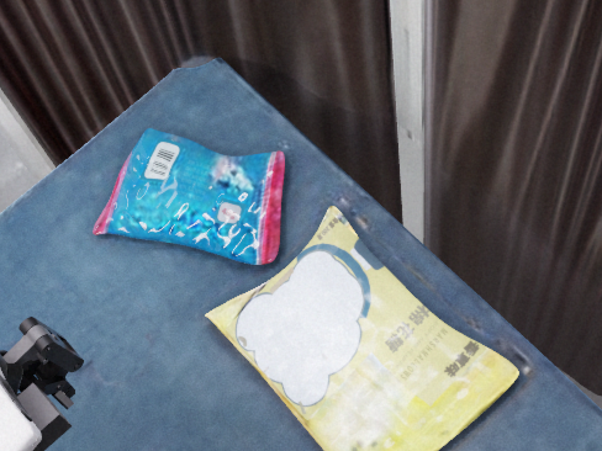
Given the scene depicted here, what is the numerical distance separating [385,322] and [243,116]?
29.2 centimetres

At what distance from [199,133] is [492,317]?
36.5 cm

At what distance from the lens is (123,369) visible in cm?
105.7

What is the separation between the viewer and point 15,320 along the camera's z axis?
1.09 meters

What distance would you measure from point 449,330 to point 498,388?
6.8 cm

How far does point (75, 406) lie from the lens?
1.05 metres

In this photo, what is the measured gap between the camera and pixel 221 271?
1.09 metres

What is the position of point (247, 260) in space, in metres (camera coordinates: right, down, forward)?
(-0.054, 0.035, 1.068)

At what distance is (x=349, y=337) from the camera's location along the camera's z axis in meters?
1.00

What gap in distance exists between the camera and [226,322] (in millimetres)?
1041

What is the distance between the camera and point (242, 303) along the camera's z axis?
104.6 cm

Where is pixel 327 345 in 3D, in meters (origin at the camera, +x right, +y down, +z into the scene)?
(0.024, 0.112, 1.001)

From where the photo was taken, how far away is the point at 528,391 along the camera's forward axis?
3.305 feet

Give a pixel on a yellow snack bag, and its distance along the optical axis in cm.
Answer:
[348, 353], 99.6 cm

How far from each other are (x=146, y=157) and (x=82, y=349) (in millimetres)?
213
